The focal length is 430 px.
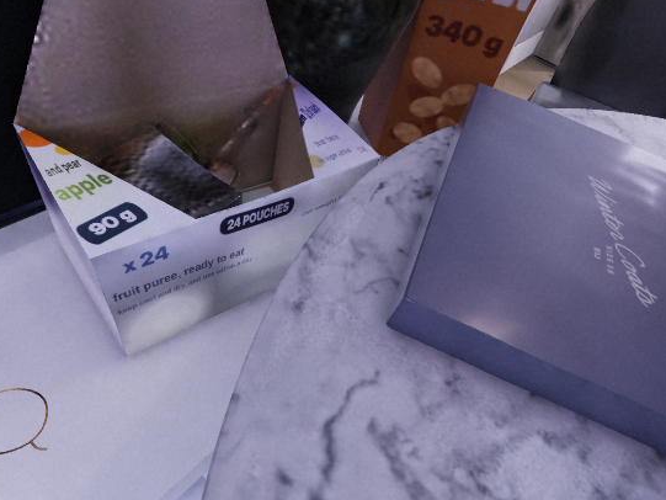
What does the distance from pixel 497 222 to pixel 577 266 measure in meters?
0.059

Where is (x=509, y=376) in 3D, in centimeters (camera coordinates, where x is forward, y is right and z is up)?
(25.1, 10.1, -7.3)

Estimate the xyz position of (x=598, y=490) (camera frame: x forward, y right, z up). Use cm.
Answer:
(22.5, 13.7, -12.4)

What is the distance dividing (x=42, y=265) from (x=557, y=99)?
1.337m

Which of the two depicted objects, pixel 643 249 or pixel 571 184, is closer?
pixel 643 249

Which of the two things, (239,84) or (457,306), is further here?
(239,84)

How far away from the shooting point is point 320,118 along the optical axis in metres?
0.403

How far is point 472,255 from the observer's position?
0.278 metres

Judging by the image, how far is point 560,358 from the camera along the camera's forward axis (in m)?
0.239

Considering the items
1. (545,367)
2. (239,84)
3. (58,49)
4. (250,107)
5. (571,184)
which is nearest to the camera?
(545,367)

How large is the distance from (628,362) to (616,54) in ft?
4.357

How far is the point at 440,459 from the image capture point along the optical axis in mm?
217

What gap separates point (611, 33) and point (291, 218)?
131.3cm

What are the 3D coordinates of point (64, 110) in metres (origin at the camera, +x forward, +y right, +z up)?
(0.328, -0.205, 0.106)

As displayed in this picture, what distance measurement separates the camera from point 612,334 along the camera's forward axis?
26.2cm

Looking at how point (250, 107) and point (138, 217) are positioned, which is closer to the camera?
point (138, 217)

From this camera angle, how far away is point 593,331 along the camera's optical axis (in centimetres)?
25.9

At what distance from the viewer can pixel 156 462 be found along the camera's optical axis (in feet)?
1.002

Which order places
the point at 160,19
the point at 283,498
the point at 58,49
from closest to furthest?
the point at 283,498 → the point at 58,49 → the point at 160,19

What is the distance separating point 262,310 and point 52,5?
0.278 meters

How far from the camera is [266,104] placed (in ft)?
1.483

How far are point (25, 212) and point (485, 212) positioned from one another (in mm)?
380

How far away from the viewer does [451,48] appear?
51.5 cm
